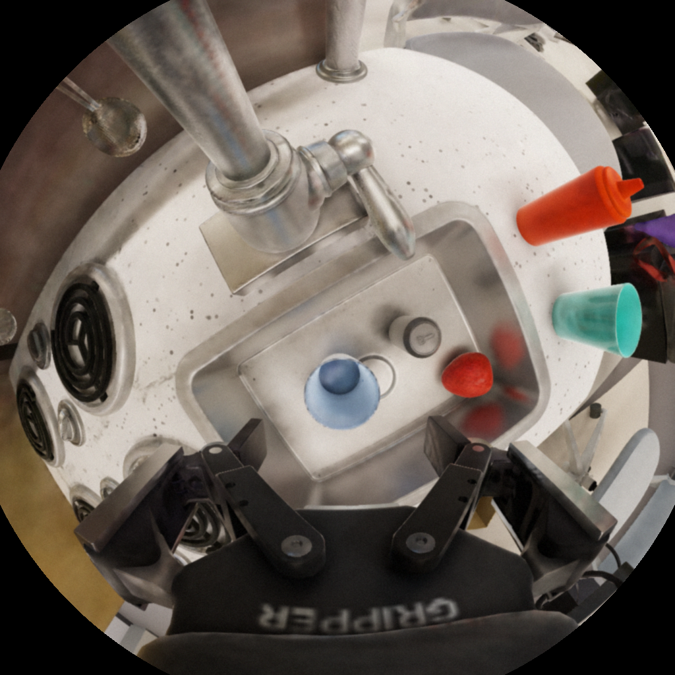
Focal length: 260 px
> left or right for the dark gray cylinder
Right
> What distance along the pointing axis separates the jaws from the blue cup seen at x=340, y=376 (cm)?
~8.3 centimeters
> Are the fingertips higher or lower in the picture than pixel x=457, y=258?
Lower
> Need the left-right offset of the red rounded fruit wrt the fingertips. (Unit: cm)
9.7 centimeters to the right
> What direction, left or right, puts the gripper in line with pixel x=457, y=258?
Right
